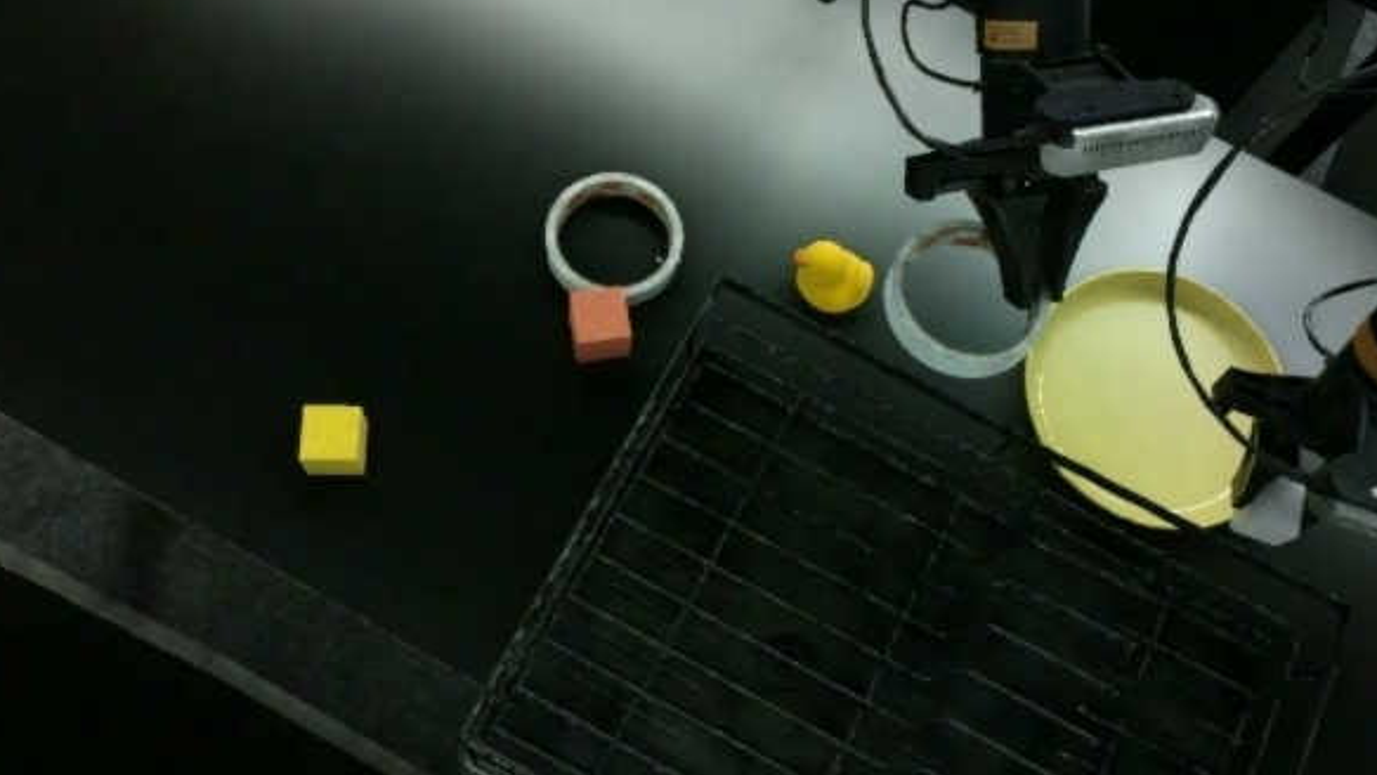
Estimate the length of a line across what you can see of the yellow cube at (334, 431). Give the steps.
Actual span ≈ 4.3 cm
Endpoints: (334, 406), (334, 474)
Span in the image = 474 - 406 = 68 px
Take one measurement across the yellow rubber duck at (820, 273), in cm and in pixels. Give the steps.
Actual span ≈ 5.5 cm
Endpoints: (793, 259), (866, 296)
Span in the image = √((866 - 793)² + (296 - 259)²) = 82 px
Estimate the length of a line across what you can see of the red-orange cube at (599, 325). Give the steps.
Actual span ≈ 4.5 cm
Endpoints: (595, 291), (604, 358)
Span in the image = √((604 - 595)² + (358 - 291)²) = 68 px
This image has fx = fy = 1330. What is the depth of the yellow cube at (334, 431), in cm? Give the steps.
Depth = focal length · actual span / span in the image = 1330 · 4.3 / 68 = 84.1 cm
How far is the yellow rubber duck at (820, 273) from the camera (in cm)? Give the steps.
Depth = focal length · actual span / span in the image = 1330 · 5.5 / 82 = 89.2 cm
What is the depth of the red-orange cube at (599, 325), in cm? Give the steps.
Depth = focal length · actual span / span in the image = 1330 · 4.5 / 68 = 88.0 cm
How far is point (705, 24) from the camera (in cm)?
98.2
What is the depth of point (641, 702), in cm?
79.1
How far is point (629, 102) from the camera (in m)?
0.95
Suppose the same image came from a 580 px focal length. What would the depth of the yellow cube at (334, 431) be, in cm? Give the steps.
Depth = focal length · actual span / span in the image = 580 · 4.3 / 68 = 36.7 cm
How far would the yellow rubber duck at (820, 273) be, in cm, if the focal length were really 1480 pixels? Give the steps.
Depth = focal length · actual span / span in the image = 1480 · 5.5 / 82 = 99.3 cm
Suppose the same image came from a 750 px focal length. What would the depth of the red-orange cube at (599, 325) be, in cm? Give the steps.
Depth = focal length · actual span / span in the image = 750 · 4.5 / 68 = 49.6 cm
